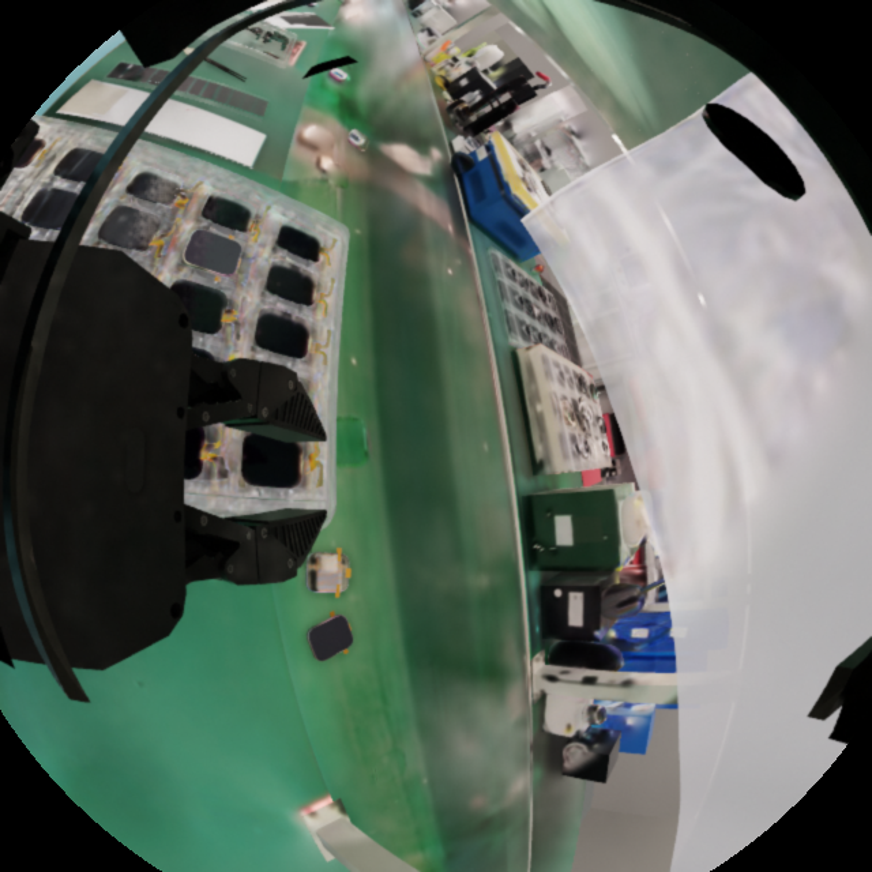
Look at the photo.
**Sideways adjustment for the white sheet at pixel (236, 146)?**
15.9 cm to the left

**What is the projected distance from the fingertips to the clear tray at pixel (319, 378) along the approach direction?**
5.0 cm

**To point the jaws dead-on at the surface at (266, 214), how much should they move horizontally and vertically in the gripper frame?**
6.8 cm to the left, 21.5 cm up

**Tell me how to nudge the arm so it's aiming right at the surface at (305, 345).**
2.6 cm to the left, 10.0 cm up

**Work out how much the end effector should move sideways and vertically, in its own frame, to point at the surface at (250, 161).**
14.3 cm to the left, 35.2 cm up

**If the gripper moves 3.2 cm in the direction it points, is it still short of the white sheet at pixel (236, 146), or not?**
No

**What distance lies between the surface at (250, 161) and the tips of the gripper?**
38.1 cm

